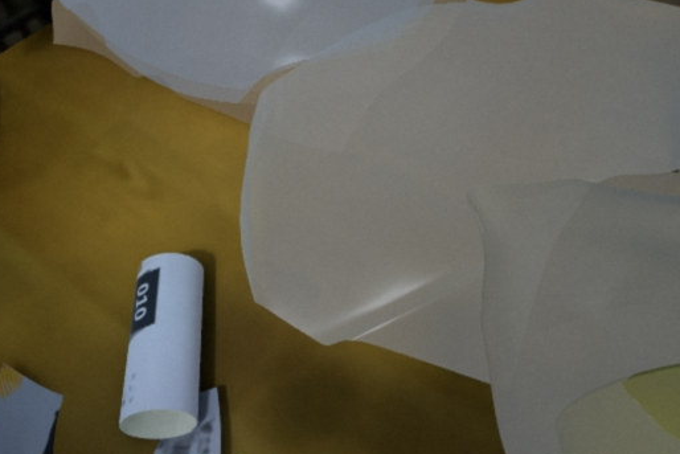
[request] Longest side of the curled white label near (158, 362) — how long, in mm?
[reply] 85 mm
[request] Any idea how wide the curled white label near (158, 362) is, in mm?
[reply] 31 mm
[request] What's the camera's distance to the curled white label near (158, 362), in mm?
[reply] 272 mm
